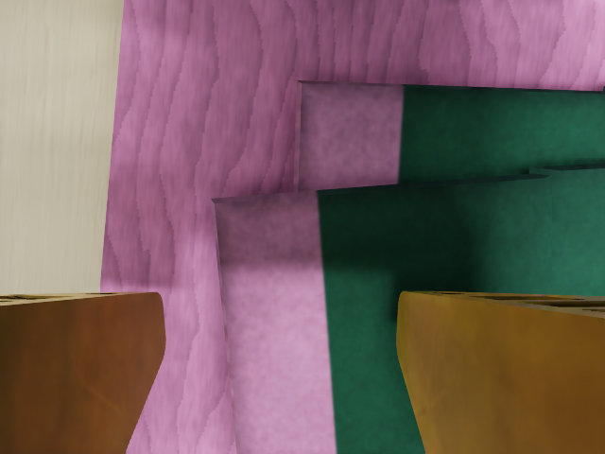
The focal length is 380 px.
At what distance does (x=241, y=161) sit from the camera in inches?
3.70

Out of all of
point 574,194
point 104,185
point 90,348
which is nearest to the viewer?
point 90,348

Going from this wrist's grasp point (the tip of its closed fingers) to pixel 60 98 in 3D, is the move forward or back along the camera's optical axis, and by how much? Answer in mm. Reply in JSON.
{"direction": "forward", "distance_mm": 81}

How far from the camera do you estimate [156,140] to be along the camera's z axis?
0.307 feet

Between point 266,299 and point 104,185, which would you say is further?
point 104,185

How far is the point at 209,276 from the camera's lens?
97 millimetres

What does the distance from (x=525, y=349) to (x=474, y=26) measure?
8.2 cm

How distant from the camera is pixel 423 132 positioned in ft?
0.290

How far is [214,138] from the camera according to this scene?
9.3 cm

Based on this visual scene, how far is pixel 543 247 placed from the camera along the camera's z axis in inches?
3.40

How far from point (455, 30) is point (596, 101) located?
0.036 meters

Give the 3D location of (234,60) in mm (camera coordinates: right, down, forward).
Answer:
(-16, -40, 92)

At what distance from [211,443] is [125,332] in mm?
54

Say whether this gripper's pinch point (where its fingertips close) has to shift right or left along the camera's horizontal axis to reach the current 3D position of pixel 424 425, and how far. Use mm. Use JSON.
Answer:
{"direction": "right", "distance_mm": 26}

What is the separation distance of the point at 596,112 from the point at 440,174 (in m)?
0.038

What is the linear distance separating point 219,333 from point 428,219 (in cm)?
5.9

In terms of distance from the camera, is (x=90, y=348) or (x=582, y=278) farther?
(x=582, y=278)

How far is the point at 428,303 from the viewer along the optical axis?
0.063 metres

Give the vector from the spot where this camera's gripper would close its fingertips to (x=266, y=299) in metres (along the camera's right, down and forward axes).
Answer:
(-0.003, -0.003, 0.007)

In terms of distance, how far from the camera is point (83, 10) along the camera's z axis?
158 mm

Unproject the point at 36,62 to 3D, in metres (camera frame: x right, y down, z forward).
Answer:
(-0.112, -0.069, 0.160)

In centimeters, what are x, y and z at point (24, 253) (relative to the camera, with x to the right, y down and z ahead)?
(-12.3, 1.2, 16.9)

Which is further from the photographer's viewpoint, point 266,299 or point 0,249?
point 0,249

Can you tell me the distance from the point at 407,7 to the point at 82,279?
16.4cm

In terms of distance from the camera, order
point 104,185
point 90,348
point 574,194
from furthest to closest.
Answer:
1. point 104,185
2. point 574,194
3. point 90,348

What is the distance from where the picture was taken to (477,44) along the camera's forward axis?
0.298 feet

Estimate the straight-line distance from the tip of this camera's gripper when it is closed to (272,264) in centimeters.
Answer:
1.3
